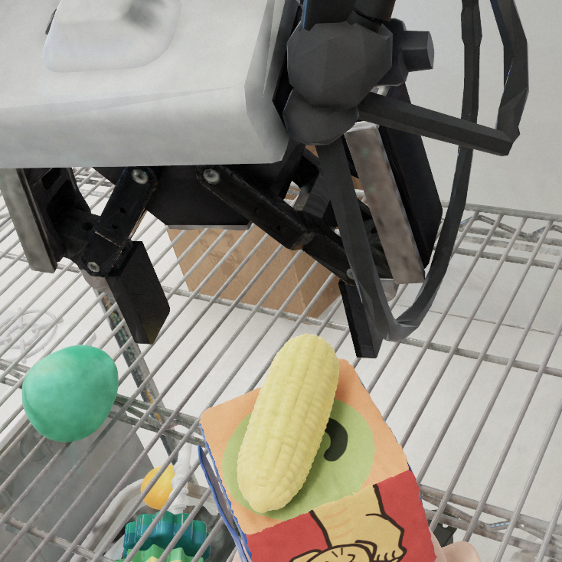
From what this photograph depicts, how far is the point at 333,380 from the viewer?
1.315 ft

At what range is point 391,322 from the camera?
214 mm

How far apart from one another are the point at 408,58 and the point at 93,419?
48.0 cm

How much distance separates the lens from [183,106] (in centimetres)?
16.1

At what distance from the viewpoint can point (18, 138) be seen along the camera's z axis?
180 mm

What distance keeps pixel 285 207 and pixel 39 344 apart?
3.038 ft

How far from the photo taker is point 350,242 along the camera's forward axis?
0.18 meters

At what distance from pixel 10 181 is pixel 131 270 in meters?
0.06

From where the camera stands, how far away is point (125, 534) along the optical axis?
3.353ft

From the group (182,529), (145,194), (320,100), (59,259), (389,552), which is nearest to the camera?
(320,100)

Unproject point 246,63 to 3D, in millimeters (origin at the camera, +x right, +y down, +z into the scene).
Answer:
(-6, -38, 158)

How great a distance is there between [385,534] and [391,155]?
0.20m

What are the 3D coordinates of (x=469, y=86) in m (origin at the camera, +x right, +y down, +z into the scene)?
(0.063, -0.065, 0.299)

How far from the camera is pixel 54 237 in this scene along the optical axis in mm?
333

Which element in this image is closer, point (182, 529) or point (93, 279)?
point (93, 279)

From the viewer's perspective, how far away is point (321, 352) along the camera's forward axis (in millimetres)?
401

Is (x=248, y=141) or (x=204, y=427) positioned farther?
(x=204, y=427)
